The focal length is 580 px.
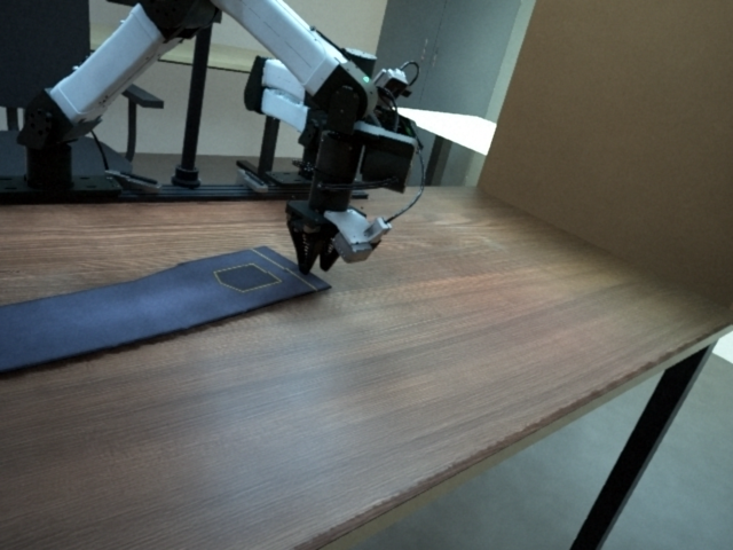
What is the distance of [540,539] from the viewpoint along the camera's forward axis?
1501mm

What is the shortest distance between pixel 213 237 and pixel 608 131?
3.074 feet

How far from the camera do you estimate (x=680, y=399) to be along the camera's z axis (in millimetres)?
1187

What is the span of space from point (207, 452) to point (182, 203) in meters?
0.607

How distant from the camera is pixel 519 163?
1513mm

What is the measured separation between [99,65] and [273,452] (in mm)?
583

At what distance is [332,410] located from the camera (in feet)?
1.954

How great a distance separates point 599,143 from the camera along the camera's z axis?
1.346 metres

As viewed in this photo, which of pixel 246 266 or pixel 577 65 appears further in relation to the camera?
pixel 577 65

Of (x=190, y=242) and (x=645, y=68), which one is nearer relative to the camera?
(x=190, y=242)

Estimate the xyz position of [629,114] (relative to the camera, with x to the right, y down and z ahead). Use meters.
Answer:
(0.584, -0.358, 1.288)

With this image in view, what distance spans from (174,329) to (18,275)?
0.695ft

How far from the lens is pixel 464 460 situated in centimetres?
57.4

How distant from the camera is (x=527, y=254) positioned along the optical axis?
3.919 ft

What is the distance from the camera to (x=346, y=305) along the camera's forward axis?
811 millimetres

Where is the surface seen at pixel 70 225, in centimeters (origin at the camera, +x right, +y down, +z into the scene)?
(-42.8, -7.2, 83.7)

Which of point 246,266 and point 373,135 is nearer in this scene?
point 373,135
